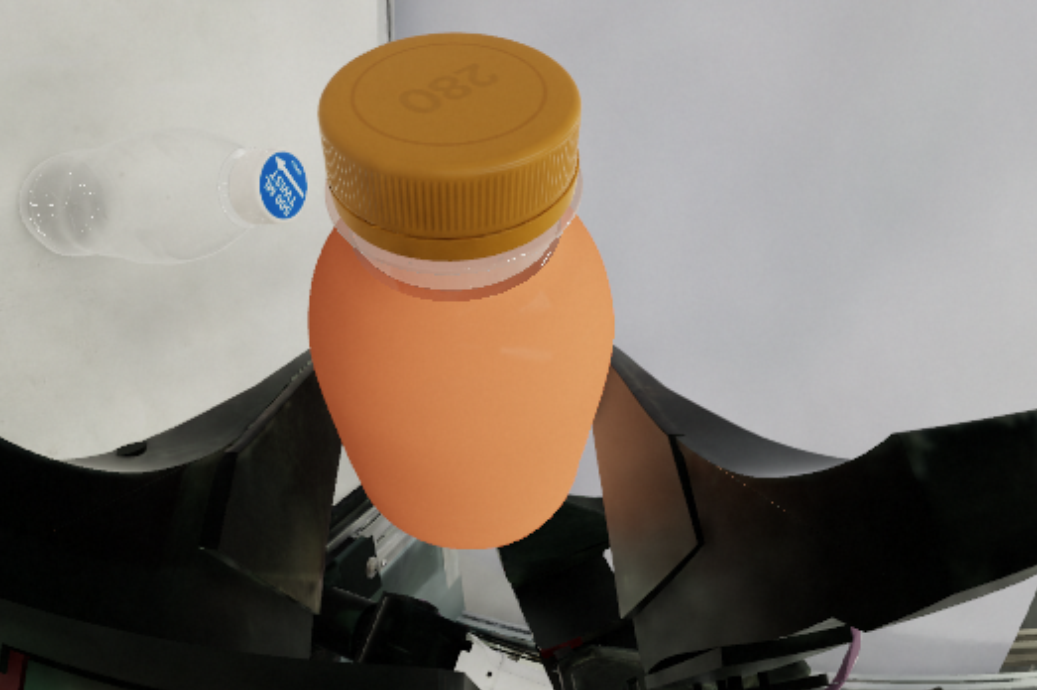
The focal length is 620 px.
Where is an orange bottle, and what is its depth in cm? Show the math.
Pixel: (482, 437)
Edge pixels: (317, 375), (614, 337)
Size in the image = sqrt((614 - 317)**2 + (375 - 337)**2) = 299 px
Real size ~ 5.5 cm
Distance from the camera = focal length * real size / size in the image = 620 * 5.5 / 299 = 11.4 cm
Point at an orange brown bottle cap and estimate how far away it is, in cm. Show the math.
Pixel: (466, 110)
Edge pixels: (319, 134), (578, 134)
Size in the image = 578 - 319 = 259 px
Real size ~ 3.6 cm
Distance from the camera = focal length * real size / size in the image = 620 * 3.6 / 259 = 8.6 cm
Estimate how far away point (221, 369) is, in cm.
44.7
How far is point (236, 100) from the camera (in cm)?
44.7
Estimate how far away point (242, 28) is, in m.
0.443
